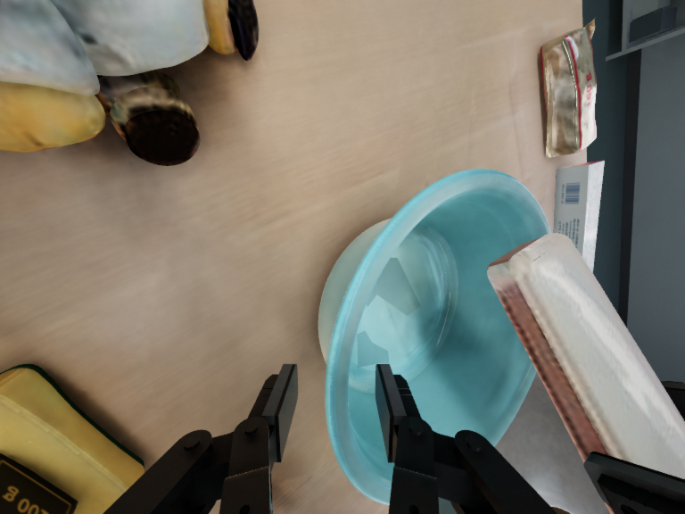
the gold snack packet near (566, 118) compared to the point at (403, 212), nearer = point at (403, 212)
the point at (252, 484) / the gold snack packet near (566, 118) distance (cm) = 47
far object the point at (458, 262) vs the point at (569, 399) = point at (458, 262)
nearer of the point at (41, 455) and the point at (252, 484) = point at (252, 484)
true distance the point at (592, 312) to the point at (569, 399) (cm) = 4
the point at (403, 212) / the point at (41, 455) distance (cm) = 21
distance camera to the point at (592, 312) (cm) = 13
